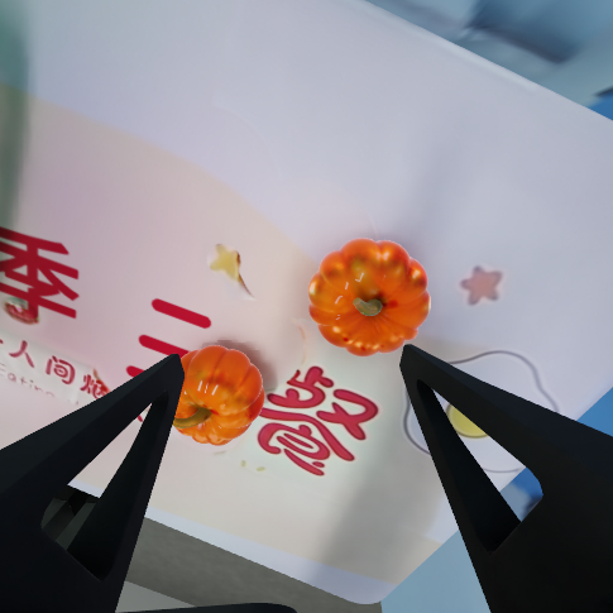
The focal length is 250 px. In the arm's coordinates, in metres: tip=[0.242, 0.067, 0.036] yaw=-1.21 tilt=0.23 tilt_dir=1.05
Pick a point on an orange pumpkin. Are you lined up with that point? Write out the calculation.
Orange pumpkin: at (381, 302)
Where the gripper would land: (308, 285)
Offset right in the image ≈ 0.050 m
Offset up in the image ≈ 0.006 m (as if seen from straight overhead; perspective puts the point's pixel below the landing spot)
Image right, in the arm's axes = (cos(yaw), sin(yaw)) = (cos(-1.21), sin(-1.21)) = (0.353, -0.936)
Image up, in the arm's axes = (-sin(yaw), cos(yaw)) = (0.936, 0.353)
Move = offset right × image right + offset up × image up = 0.050 × (0.353, -0.936) + 0.006 × (0.936, 0.353) = (0.023, -0.045) m
Goal = tip + move = (0.242, 0.067) + (0.023, -0.045) = (0.265, 0.022) m
Distance to move = √(0.023² + (-0.045)²) = 0.051 m
Lined up (within 0.02 m)? 0.051 ≥ 0.02, so no
